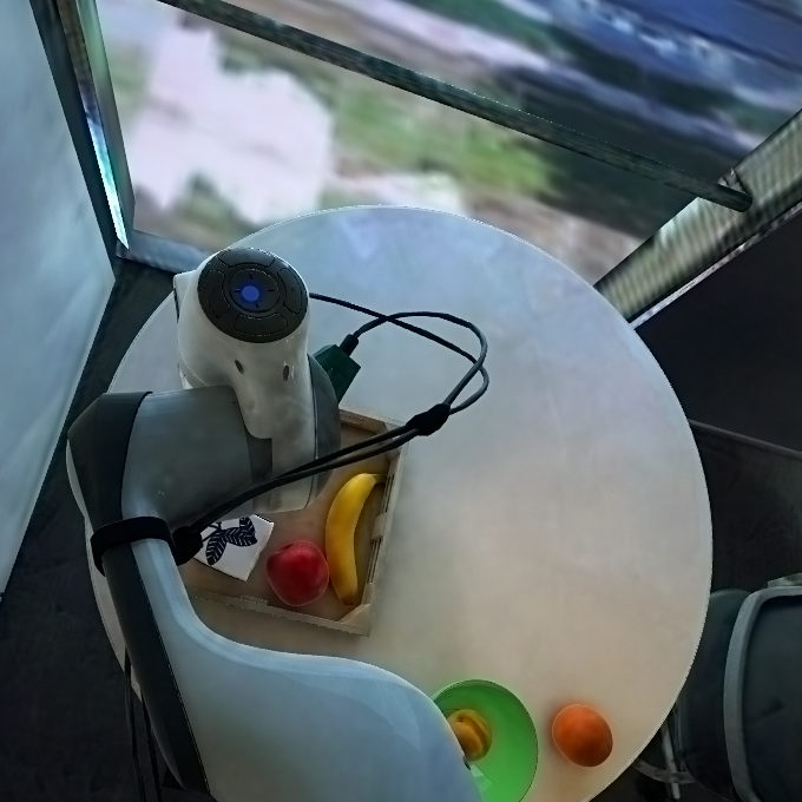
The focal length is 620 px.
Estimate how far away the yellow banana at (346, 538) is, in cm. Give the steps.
True span ≈ 15.2 cm
Edges: (334, 588), (363, 474)
Apparent span = sqrt((363 - 334)^2 + (588 - 474)^2) = 118 px
Distance = focal length * true span / apparent span = 620 * 15.2 / 118 = 79.9 cm
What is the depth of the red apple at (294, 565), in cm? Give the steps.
True span ≈ 7.7 cm
Edges: (285, 546), (312, 600)
Apparent span = sqrt((312 - 285)^2 + (600 - 546)^2) = 60 px
Distance = focal length * true span / apparent span = 620 * 7.7 / 60 = 79.6 cm
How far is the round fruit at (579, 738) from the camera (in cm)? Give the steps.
True span ≈ 7.0 cm
Edges: (563, 754), (602, 716)
Apparent span = sqrt((602 - 563)^2 + (754 - 716)^2) = 54 px
Distance = focal length * true span / apparent span = 620 * 7.0 / 54 = 80.4 cm
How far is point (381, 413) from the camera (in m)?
0.89
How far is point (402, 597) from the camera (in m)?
0.83
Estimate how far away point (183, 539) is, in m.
0.39
